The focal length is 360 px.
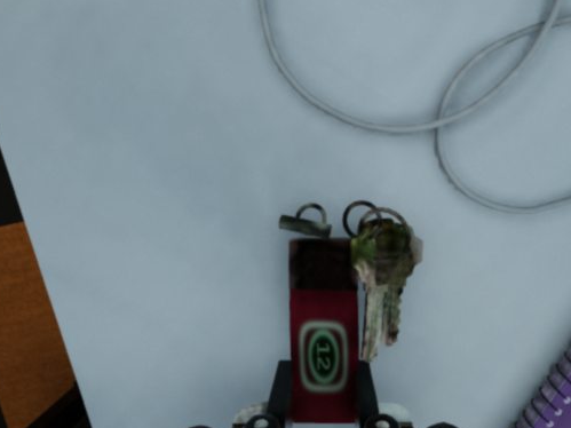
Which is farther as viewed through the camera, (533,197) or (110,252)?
(110,252)

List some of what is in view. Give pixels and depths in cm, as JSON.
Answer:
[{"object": "keys", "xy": [391, 254], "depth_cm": 15.1}]

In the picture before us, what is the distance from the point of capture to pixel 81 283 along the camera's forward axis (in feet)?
0.713

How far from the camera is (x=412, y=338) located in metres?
0.195

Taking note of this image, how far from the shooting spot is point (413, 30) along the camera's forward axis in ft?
0.561

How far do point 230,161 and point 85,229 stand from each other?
0.088m

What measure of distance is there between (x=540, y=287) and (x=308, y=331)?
13.0 centimetres

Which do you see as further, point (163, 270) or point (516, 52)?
point (163, 270)

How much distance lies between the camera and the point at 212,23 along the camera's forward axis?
0.608ft

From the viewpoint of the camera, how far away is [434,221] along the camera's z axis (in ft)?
0.602

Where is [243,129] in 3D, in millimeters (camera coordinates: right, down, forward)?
(-21, -44, 191)

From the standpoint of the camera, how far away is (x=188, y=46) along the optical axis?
0.620 feet

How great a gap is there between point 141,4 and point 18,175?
0.112m

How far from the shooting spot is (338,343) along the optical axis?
157 mm

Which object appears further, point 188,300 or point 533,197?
point 188,300

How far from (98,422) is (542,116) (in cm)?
29.9

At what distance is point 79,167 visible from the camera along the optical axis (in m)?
0.207

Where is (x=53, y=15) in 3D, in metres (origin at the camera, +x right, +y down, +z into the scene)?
(-0.117, -0.102, 0.197)
